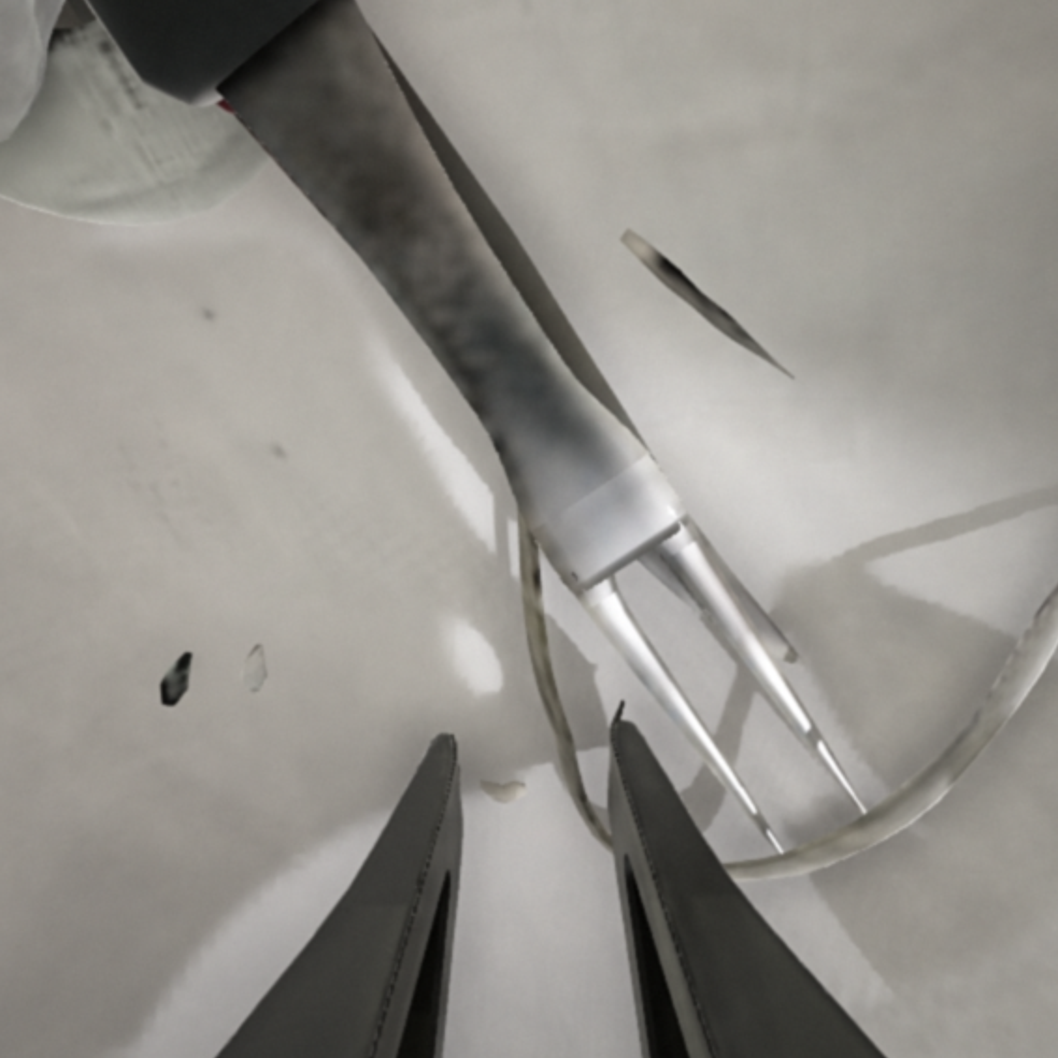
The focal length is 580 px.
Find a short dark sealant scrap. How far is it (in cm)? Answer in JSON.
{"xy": [728, 322], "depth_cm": 7.7}
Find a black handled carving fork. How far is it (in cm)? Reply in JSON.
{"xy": [346, 135], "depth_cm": 4.2}
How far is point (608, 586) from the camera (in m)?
0.08
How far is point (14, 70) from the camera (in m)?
0.06
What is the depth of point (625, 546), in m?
0.07
